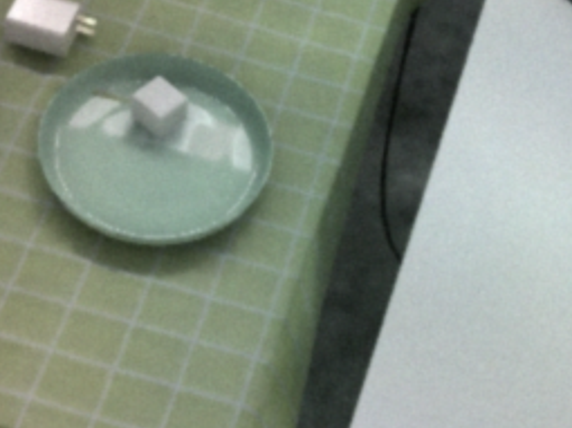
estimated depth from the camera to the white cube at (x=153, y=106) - 1.01m
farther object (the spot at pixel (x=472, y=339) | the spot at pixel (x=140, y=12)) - the spot at pixel (x=140, y=12)
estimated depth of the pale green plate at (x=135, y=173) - 1.01m
